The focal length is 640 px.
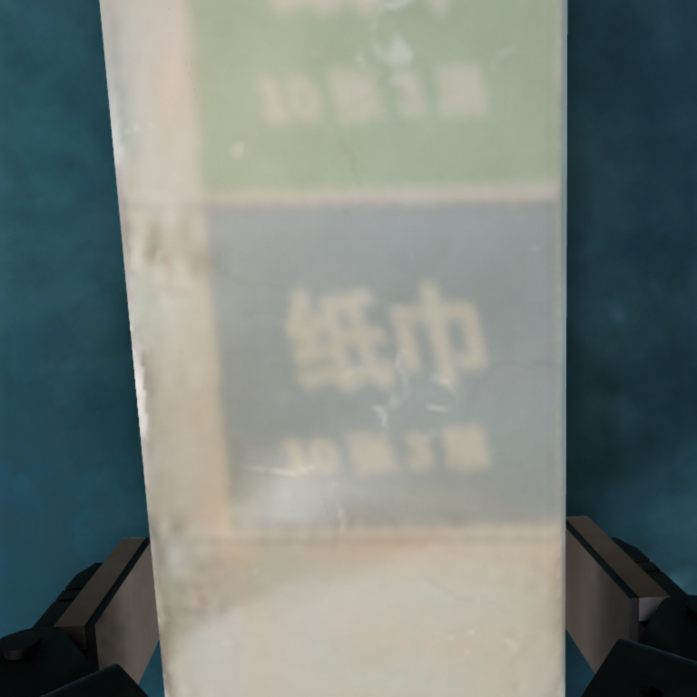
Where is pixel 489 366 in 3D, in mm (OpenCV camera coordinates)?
(24, 3, 110)

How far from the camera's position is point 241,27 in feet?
0.330

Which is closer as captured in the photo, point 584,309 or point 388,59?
point 388,59

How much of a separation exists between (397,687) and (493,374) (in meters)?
0.061

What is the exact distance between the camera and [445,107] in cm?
10.3

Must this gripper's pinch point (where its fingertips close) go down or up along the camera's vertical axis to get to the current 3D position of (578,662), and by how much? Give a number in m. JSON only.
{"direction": "down", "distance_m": 0.035}

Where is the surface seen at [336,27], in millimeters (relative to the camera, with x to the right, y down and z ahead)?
(-2, -51, 101)

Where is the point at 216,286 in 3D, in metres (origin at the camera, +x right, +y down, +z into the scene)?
(-0.022, -0.010, 0.106)

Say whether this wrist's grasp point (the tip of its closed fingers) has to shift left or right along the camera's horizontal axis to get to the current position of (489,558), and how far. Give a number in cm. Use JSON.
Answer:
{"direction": "right", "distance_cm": 2.4}

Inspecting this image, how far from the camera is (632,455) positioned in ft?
0.523

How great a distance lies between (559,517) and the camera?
0.115 metres

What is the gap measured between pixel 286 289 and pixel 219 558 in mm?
49

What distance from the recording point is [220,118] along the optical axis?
0.336 feet

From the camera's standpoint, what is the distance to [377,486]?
0.369 feet

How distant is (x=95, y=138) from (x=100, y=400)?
6.1 centimetres

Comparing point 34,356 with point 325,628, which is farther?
point 34,356

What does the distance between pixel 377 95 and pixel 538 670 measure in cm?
10.7

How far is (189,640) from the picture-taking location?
0.115 metres

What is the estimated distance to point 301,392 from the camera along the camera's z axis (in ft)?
0.359

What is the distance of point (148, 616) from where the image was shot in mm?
128

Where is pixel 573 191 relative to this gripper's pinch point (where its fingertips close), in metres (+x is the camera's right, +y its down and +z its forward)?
(0.051, -0.084, 0.004)

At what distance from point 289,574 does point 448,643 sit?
0.106 feet

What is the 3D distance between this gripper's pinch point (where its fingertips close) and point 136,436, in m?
0.060

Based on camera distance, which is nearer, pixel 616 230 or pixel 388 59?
pixel 388 59
